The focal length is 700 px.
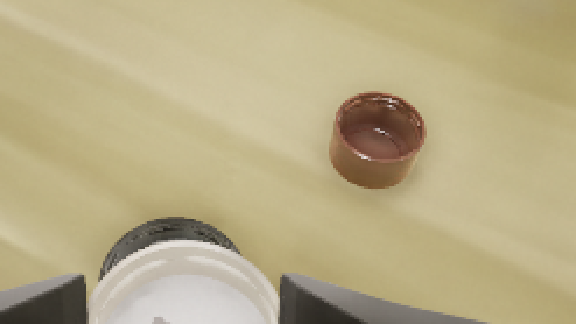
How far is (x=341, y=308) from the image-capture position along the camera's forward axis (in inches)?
2.52

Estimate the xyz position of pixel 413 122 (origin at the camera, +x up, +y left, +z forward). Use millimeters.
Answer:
(13, -41, 242)

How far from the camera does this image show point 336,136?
23.3cm

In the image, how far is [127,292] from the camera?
111 millimetres

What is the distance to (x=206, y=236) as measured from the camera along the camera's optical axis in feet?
0.70

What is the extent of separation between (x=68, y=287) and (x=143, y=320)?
28mm

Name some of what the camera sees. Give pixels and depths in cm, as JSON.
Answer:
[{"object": "dark red bottle cap", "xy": [371, 148], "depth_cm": 24.9}]

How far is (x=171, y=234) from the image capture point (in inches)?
8.51

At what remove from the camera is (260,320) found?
11.2 centimetres

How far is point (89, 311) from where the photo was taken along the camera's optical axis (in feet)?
0.33

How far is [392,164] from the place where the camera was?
228mm

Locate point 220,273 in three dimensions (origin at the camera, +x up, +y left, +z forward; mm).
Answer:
(-18, 11, 113)

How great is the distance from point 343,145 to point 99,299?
0.454ft
